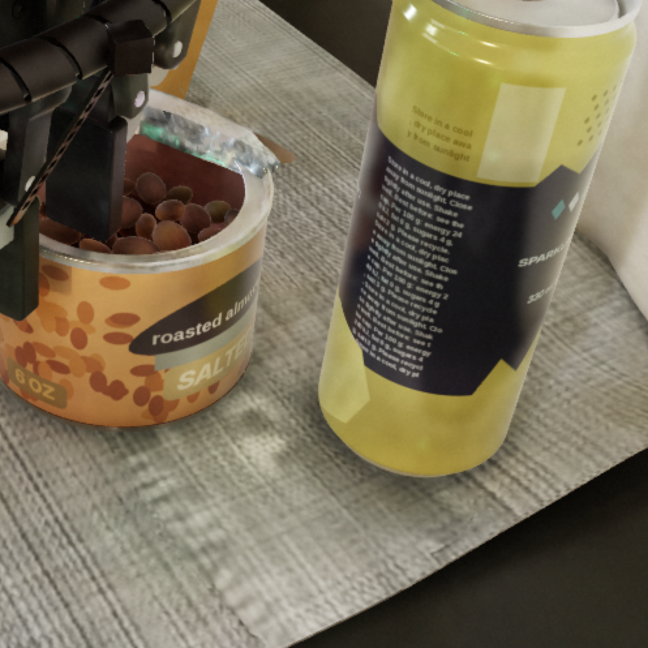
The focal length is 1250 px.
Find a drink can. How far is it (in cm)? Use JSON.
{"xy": [468, 59], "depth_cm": 27.4}
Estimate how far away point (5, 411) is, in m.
0.367
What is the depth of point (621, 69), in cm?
28.2
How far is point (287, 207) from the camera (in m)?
0.460
